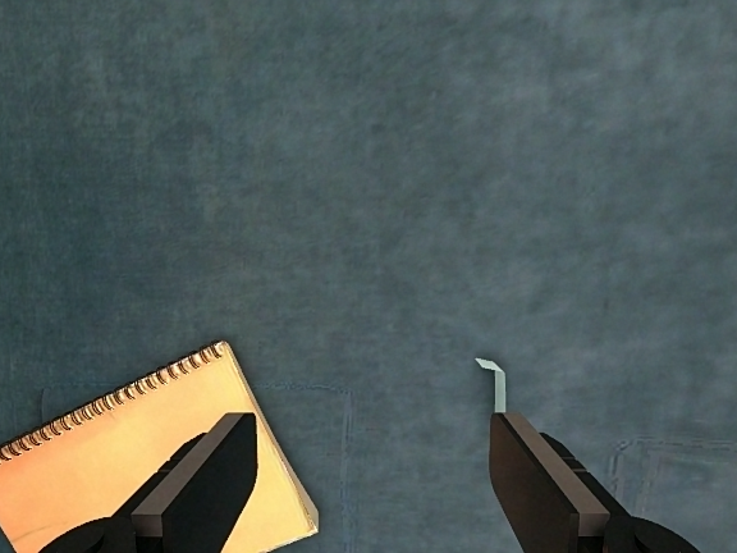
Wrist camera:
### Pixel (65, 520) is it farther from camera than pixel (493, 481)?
yes

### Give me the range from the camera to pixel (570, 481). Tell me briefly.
About 6.1 cm.

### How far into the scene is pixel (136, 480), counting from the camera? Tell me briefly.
Looks like 24.6 cm.

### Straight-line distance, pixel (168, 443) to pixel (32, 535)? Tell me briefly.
Roughly 12.7 cm.

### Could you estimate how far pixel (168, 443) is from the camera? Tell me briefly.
24.3 cm.

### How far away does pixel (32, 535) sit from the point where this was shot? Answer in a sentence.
It's 25.2 cm away.

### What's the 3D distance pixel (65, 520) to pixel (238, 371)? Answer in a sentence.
It comes to 17.2 cm.

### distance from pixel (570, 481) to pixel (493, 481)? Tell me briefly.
Roughly 3.3 cm.

